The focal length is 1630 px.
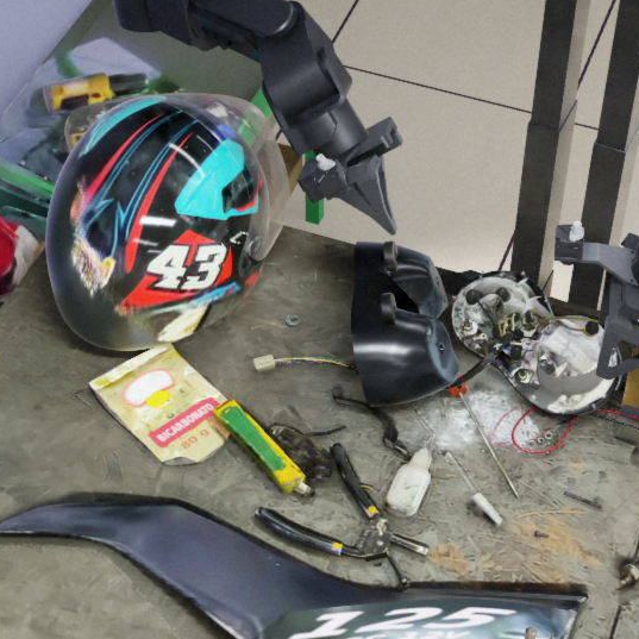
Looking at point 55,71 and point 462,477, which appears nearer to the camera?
point 462,477

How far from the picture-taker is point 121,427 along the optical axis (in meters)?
1.761

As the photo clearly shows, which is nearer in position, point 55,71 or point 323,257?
point 323,257

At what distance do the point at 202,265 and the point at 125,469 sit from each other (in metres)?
0.231

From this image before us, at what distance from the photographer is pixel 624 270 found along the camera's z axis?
1462mm

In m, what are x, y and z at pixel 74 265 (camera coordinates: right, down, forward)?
(-0.258, -0.056, 1.709)

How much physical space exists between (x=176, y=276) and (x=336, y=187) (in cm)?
26.2

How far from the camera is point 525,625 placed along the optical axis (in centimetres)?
155.9

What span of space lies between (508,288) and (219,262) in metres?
0.327

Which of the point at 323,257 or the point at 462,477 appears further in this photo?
the point at 323,257

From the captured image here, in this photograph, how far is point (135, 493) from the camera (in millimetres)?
1703

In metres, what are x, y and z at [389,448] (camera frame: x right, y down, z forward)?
(0.075, 0.137, 1.742)

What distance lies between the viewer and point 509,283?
1813 millimetres

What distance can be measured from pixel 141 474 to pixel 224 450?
0.092 meters

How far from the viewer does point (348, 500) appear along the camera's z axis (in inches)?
66.81

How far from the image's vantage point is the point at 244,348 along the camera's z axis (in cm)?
183.6

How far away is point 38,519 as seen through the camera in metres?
1.672

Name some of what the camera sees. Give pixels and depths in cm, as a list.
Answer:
- wire stripper pliers (383, 536): 165.5 cm
- black teal helmet (193, 189): 171.0 cm
- cream packet (151, 409): 176.9 cm
- black plastic cover (401, 359): 169.6 cm
